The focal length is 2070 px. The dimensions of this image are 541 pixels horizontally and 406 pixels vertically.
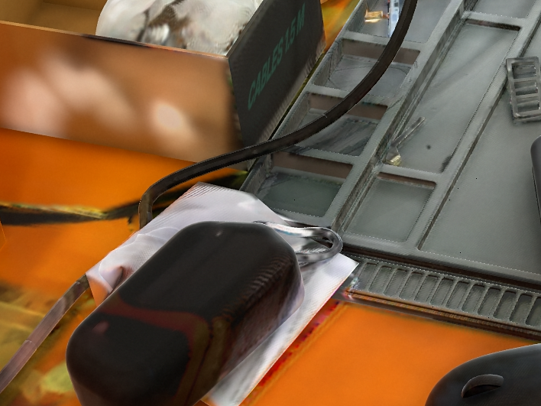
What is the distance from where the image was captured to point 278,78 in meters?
0.905

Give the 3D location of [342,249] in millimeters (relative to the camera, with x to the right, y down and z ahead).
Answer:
(29, 19, 842)

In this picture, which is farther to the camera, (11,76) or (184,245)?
(11,76)

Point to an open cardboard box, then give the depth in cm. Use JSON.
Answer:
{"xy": [70, 40], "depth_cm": 88.2}

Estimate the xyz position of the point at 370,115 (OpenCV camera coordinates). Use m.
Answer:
(0.043, -0.038, 0.903)

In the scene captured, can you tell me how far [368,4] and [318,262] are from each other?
0.176 meters

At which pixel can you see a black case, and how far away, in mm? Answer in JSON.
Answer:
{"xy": [128, 365], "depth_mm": 767}

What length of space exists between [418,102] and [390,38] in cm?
4.0

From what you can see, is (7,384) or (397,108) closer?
(7,384)

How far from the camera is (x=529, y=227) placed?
838 mm

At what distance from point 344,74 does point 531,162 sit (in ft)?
0.347

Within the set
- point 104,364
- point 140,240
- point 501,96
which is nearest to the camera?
point 104,364

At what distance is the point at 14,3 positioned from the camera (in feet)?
3.212

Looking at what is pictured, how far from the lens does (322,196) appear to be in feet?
2.850

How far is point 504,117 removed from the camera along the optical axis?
89.3 cm

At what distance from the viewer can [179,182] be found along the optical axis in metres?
0.875

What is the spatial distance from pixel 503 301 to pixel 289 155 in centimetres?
12.5

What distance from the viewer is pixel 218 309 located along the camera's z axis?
0.782m

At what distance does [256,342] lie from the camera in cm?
79.9
